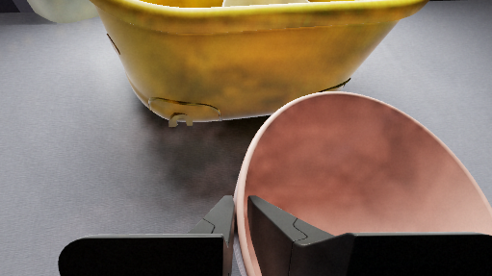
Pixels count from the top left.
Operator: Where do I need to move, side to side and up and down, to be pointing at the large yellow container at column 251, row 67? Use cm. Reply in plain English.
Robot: You point straight at the large yellow container after moving 1.9 centimeters right and 7.5 centimeters up.
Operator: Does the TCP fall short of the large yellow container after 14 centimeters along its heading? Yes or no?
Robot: No
